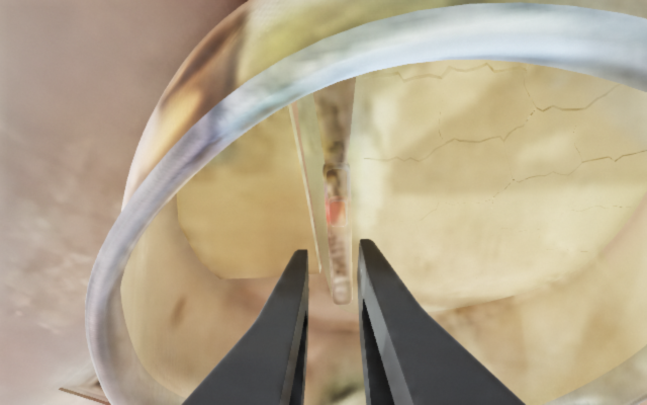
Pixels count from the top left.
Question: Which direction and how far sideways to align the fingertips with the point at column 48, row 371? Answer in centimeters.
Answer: Looks like 15.9 centimeters to the left.

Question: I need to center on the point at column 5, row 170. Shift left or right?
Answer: Hmm, left.

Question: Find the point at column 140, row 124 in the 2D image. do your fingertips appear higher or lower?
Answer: In the 2D image, the fingertips appear lower than the point at column 140, row 124.

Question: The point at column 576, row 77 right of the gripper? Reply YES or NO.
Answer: YES

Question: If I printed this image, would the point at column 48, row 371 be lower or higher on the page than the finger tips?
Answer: The point at column 48, row 371 is lower in the image.

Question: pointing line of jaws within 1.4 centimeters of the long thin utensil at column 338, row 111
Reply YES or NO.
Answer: NO

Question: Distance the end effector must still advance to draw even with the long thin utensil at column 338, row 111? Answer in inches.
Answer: Around 0.9 inches to go.

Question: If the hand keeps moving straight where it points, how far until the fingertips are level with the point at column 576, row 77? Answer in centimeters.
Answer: 1.8 centimeters or so.

